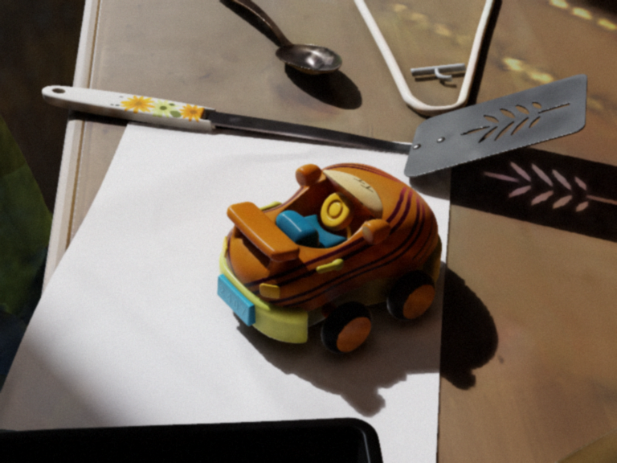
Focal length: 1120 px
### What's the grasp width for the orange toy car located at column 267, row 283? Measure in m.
0.118

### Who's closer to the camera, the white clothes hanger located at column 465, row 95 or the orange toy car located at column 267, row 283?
orange toy car

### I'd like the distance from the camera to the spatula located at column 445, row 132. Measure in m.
0.719

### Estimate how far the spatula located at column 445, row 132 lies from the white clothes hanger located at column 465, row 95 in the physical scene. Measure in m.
0.059

